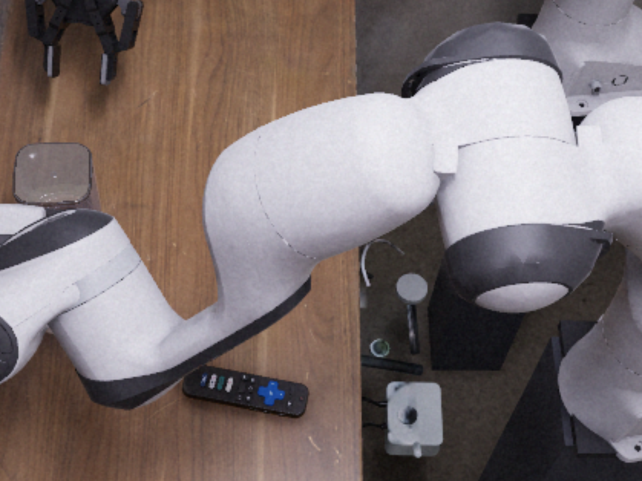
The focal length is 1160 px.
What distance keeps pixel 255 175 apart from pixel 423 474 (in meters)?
1.484

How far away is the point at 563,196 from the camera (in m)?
0.801

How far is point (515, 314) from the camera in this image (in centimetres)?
212.3

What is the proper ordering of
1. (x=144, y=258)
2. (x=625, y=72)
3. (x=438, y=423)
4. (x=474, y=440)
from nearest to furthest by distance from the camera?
(x=144, y=258), (x=625, y=72), (x=438, y=423), (x=474, y=440)

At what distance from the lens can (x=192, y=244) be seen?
1.433 metres

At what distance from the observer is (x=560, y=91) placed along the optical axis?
842 mm

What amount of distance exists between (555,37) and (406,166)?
2.630 ft

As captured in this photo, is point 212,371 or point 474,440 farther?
point 474,440

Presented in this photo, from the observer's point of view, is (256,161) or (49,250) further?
(49,250)

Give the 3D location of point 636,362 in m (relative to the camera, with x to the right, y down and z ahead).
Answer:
(0.331, 0.128, 1.196)

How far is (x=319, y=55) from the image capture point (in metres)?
1.603

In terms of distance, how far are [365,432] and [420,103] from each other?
1.493 m

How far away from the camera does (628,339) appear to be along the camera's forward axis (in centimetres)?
118.1

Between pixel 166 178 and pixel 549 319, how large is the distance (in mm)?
1164

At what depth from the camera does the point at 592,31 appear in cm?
148.1

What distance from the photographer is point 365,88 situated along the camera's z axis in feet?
7.984

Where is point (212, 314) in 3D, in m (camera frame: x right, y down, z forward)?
(-0.087, 0.060, 0.945)

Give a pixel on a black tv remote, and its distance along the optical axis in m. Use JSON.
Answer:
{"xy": [199, 385], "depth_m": 1.313}
